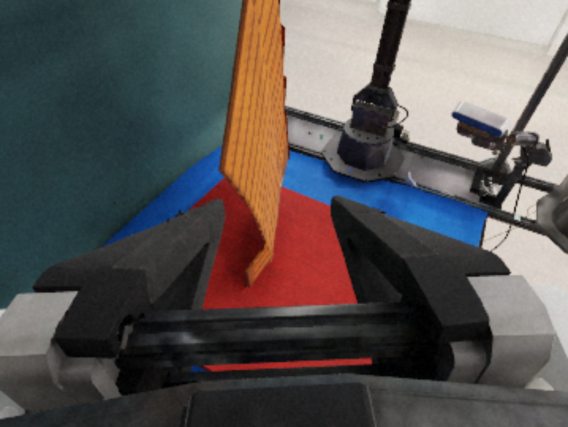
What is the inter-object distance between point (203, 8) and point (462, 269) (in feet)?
2.934

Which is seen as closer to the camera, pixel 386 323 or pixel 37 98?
pixel 386 323

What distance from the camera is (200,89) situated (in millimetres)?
896

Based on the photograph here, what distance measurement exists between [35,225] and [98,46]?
321 mm

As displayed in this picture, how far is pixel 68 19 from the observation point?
56.9cm

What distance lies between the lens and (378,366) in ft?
0.353

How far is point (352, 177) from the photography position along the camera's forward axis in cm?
87.3

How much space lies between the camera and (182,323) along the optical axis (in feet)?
0.289

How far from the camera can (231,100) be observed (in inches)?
10.77

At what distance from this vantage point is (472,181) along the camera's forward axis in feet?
2.960

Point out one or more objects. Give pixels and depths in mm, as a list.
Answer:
- polo shirt (255, 128): 359 mm

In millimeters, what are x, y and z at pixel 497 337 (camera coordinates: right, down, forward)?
(46, 27, 73)

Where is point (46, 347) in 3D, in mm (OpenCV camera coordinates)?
(-48, 27, 72)

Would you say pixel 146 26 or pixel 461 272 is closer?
pixel 461 272

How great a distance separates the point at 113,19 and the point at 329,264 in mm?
562

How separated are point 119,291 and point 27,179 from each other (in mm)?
626

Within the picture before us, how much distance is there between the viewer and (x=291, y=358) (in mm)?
87

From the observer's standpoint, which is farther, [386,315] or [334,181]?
[334,181]
